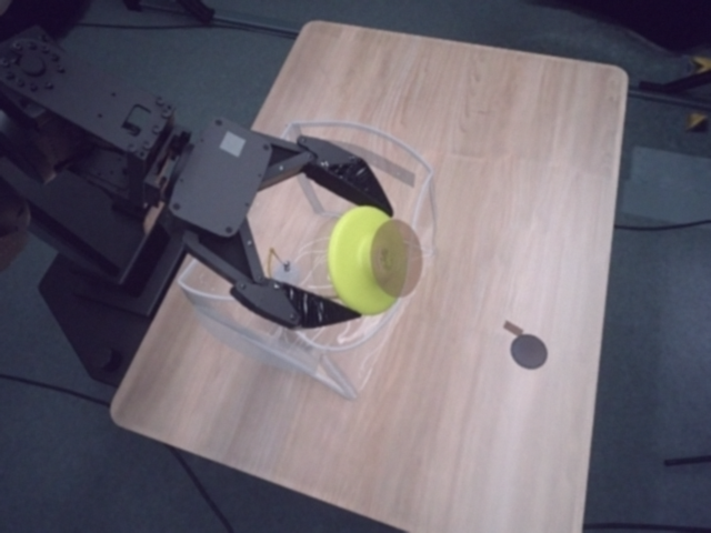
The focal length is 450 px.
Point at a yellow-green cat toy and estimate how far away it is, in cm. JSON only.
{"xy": [356, 242], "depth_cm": 34.6}
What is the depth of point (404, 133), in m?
0.767
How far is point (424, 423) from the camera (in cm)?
57.2
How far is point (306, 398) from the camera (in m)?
0.596
